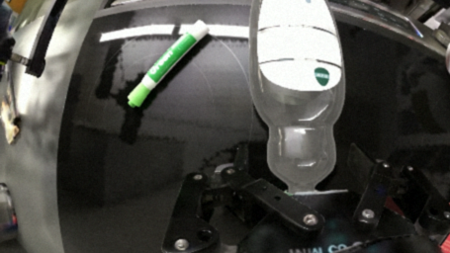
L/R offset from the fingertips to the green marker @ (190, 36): Left 11 centimeters
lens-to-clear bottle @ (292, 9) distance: 15 centimeters
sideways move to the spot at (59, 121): Left 36 centimeters
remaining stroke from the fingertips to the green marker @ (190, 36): 6 centimeters
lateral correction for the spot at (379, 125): Right
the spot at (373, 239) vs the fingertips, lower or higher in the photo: Lower
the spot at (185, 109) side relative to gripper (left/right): Left
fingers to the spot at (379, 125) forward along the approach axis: 3 centimeters
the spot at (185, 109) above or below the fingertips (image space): Above
